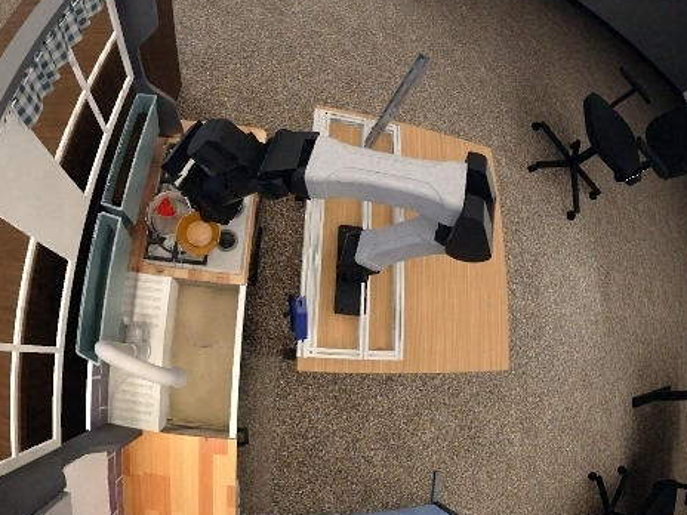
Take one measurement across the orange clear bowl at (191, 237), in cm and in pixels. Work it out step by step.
True size ≈ 6.2 cm
Edges: (186, 252), (204, 223)
Size in the image = √((204 - 186)² + (252 - 223)²) = 34 px
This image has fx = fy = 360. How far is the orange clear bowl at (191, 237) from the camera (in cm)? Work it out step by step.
Depth = focal length · true size / size in the image = 360 · 6.2 / 34 = 65.6 cm
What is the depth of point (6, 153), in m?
0.25
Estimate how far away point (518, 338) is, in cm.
148.3
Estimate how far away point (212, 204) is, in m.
0.52
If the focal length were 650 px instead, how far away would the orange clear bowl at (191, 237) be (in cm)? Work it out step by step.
Depth = focal length · true size / size in the image = 650 · 6.2 / 34 = 118.5 cm
